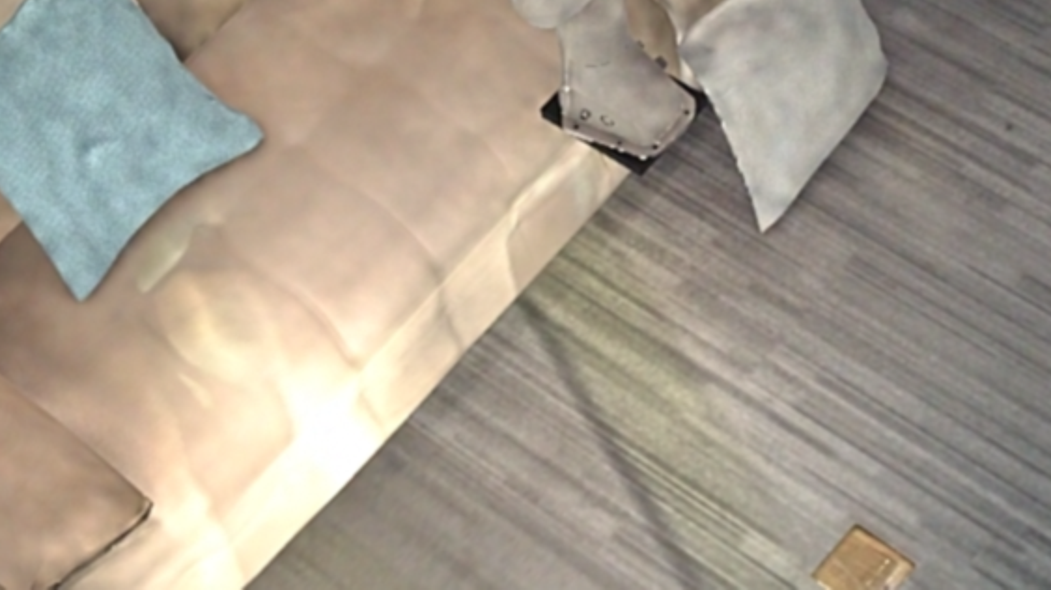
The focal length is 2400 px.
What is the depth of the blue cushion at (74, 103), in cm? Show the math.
Physical size: about 37.2 cm
Edge pixels: (5, 22), (161, 205)
Apparent size = sqrt((161 - 5)^2 + (205 - 22)^2) = 240 px
Distance from the camera = focal length * physical size / apparent size = 2400 * 37.2 / 240 = 372.0 cm
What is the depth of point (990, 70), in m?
4.288
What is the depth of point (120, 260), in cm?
382.3
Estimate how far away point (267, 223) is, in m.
3.817
